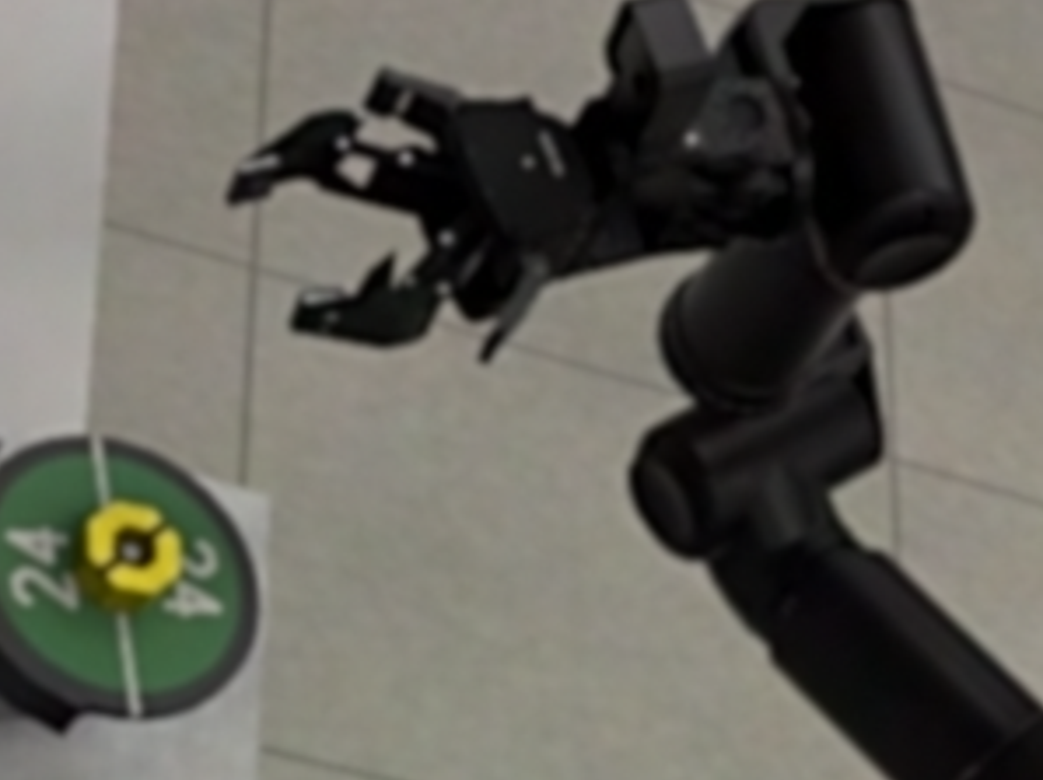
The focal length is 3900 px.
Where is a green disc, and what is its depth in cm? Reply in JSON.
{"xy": [47, 613], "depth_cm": 169.2}
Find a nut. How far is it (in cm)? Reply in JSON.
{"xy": [148, 585], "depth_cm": 169.3}
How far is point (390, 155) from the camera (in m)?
1.73
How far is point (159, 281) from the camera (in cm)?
316.8
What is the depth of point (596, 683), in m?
3.19
